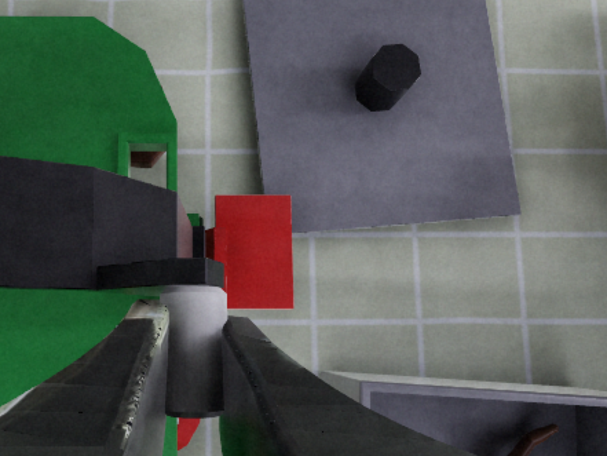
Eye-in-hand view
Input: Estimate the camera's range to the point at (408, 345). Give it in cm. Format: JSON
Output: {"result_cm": 24.9}
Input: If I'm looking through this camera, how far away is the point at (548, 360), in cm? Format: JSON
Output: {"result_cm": 26.3}
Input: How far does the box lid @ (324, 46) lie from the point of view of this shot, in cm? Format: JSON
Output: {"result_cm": 25.8}
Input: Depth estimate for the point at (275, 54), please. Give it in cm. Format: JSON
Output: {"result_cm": 25.2}
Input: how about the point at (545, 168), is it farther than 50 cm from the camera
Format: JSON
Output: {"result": false}
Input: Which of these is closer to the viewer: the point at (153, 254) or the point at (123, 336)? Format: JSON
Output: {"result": "point at (123, 336)"}
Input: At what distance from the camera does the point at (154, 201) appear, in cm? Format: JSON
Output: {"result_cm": 12.1}
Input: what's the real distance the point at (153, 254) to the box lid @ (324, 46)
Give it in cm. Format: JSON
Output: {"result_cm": 17.0}
